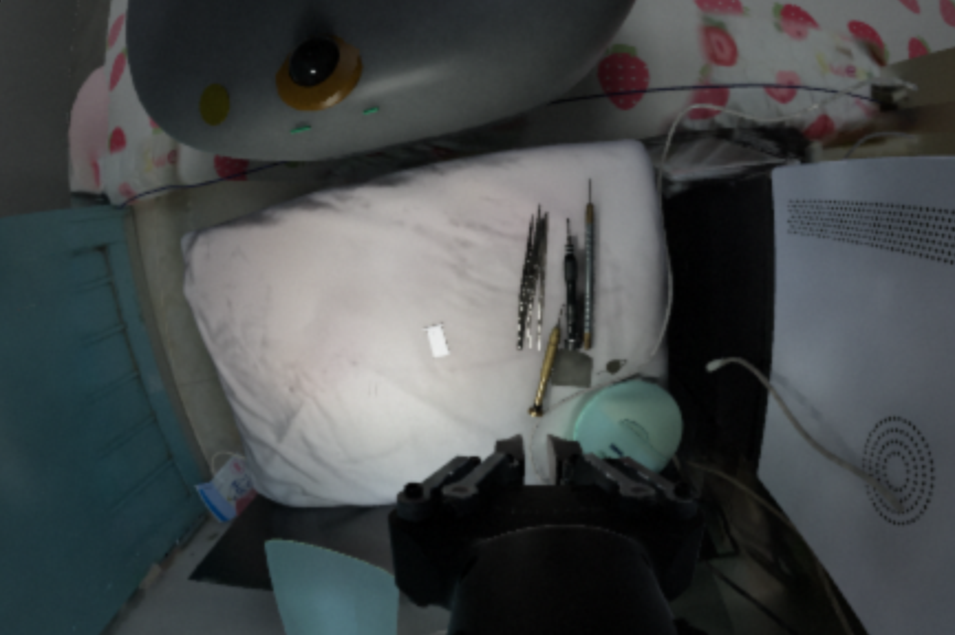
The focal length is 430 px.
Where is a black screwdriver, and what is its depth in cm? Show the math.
Location: (572, 305)
Edge pixels: (570, 236), (573, 350)
Apparent size = √((573 - 570)² + (350 - 236)²) = 114 px
Actual size ≈ 10.7 cm
Depth = focal length × actual size / apparent size = 430 × 10.7 / 114 = 40.4 cm
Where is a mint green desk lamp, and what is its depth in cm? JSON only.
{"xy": [347, 633], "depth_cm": 19.7}
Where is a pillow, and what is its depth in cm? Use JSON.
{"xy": [87, 120], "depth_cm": 48.3}
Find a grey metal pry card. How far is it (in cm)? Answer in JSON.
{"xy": [578, 378], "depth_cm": 43.2}
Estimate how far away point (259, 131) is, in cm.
28.2
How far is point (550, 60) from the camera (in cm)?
27.4
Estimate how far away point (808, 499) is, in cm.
26.7
